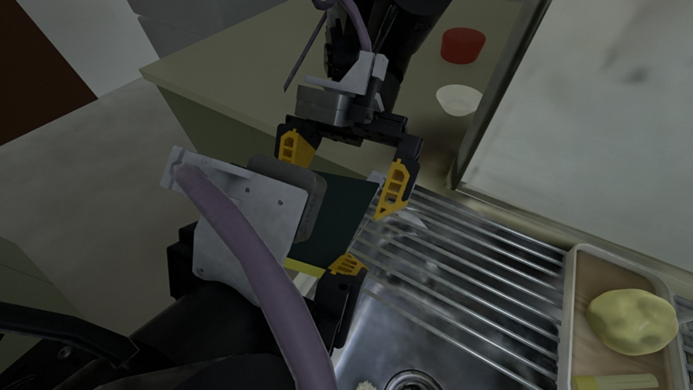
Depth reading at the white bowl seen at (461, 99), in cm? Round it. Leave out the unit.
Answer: 57
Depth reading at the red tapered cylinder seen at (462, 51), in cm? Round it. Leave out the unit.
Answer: 65
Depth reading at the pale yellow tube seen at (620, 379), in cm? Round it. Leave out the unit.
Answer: 25
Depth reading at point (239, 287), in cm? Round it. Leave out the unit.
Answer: 14
